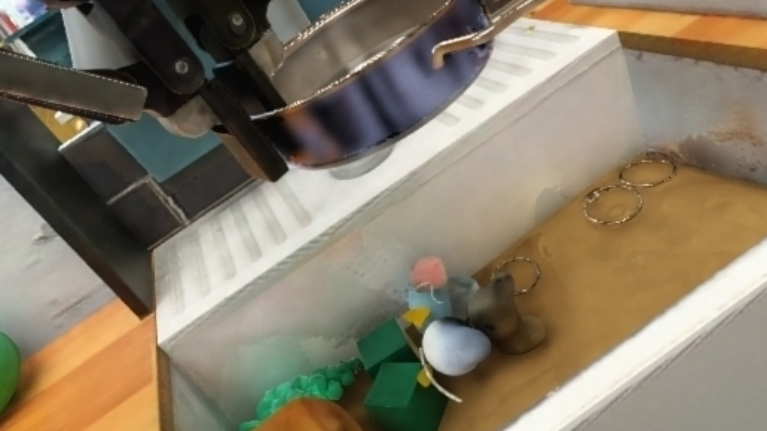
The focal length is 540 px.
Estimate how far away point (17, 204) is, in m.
0.34
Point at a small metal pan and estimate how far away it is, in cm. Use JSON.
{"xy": [390, 70], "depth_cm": 14.9}
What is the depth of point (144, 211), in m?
0.39
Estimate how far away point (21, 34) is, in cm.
29.3
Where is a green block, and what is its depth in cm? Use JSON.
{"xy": [396, 393], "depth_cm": 28.5}
